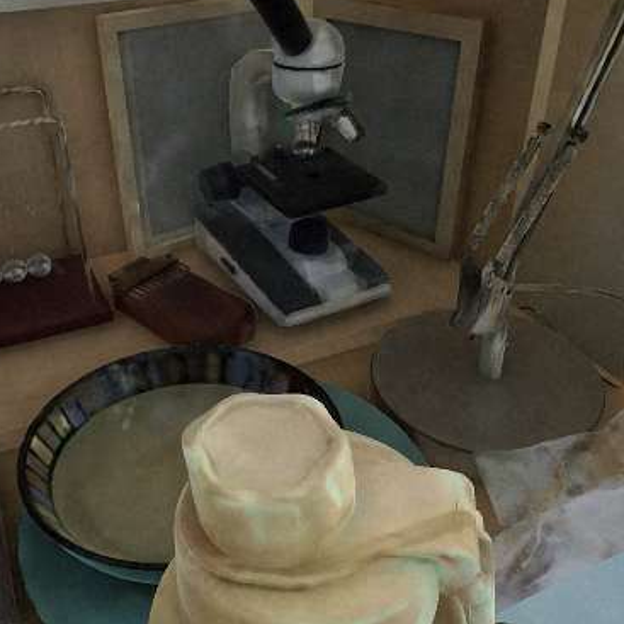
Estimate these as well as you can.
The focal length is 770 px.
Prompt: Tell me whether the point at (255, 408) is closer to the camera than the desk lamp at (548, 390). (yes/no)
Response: Yes.

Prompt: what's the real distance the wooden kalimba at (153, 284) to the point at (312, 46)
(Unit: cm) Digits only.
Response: 24.6

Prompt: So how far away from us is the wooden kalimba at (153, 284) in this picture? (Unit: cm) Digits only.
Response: 67.6

